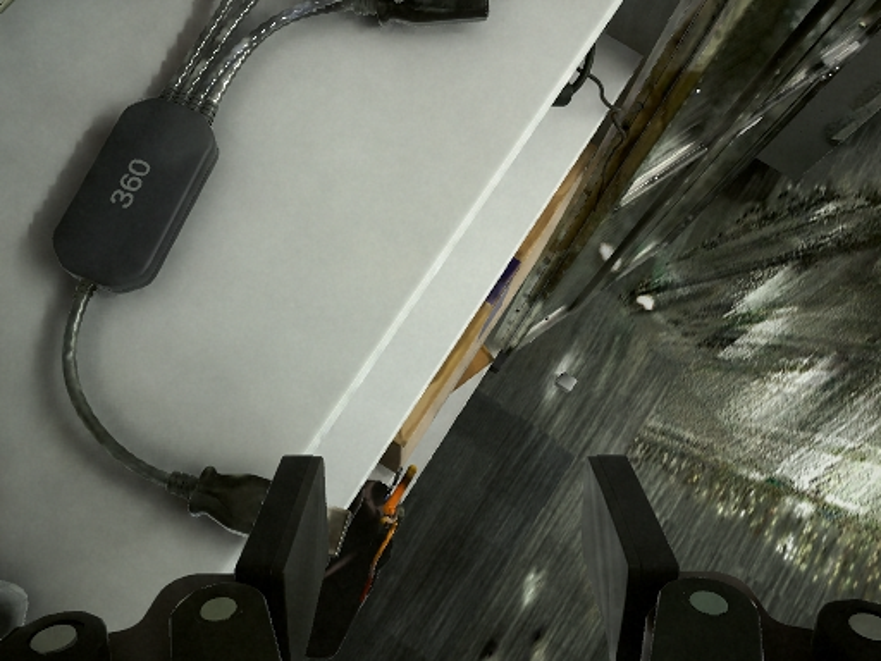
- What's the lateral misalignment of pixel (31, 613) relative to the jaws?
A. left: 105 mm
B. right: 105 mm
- A. left: 105 mm
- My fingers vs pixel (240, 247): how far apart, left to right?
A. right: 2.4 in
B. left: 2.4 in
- B. left: 2.4 in
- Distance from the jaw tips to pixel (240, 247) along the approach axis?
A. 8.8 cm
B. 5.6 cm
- A. 8.8 cm
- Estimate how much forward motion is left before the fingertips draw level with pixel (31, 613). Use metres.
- 0.031 m.
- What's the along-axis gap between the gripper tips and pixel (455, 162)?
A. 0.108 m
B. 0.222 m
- A. 0.108 m
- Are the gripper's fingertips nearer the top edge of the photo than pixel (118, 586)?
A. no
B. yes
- B. yes
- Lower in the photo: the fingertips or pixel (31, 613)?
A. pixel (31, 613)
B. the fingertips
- A. pixel (31, 613)
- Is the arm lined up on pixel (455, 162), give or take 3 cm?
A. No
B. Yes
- A. No
